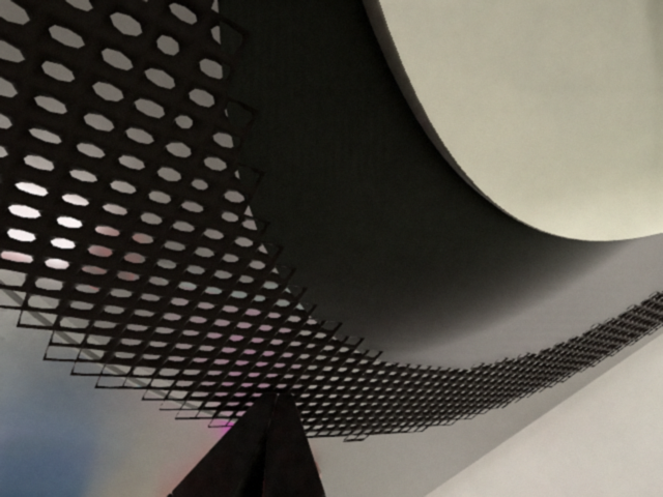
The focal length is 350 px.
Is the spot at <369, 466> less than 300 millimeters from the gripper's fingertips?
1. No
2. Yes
1
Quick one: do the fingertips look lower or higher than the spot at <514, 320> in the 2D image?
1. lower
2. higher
1
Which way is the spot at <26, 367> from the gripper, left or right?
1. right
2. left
2
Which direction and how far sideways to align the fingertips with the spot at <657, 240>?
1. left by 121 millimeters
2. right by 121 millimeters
2
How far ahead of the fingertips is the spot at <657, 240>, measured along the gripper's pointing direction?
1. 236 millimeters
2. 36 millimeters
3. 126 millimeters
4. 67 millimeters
2
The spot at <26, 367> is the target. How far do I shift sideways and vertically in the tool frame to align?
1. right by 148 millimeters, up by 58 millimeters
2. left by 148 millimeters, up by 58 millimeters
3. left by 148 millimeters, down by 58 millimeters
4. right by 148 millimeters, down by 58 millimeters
3
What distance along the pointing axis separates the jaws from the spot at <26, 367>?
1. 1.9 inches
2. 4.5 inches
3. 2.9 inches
3
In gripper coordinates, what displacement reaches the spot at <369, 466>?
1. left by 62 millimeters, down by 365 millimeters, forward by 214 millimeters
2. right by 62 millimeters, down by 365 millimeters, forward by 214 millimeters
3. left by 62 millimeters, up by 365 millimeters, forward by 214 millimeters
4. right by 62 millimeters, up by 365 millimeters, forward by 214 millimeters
2
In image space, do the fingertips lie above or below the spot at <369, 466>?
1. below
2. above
2
